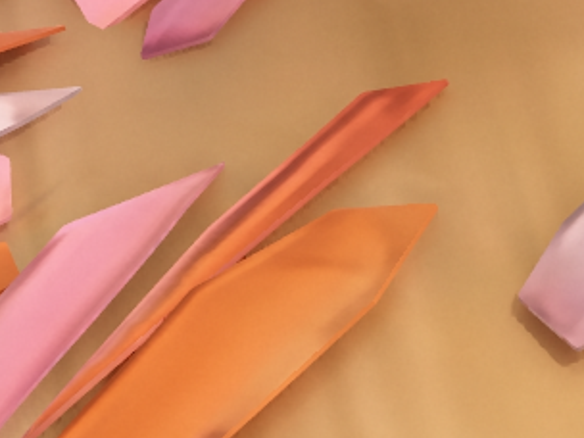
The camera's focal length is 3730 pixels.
- measured depth of the surface at <114, 275>: 43.8 centimetres.
- range to the surface at <285, 377>: 42.3 centimetres.
- 3D dist the surface at <350, 317> to the surface at <81, 262>: 3.3 centimetres.
- lens-to-surface at <41, 281> distance: 43.8 centimetres.
- the surface at <400, 93> z-depth: 46.8 centimetres.
- the surface at <350, 317> z-depth: 43.1 centimetres.
- the surface at <81, 262> distance from lens: 44.0 centimetres.
- measured depth of the surface at <377, 231>: 44.5 centimetres.
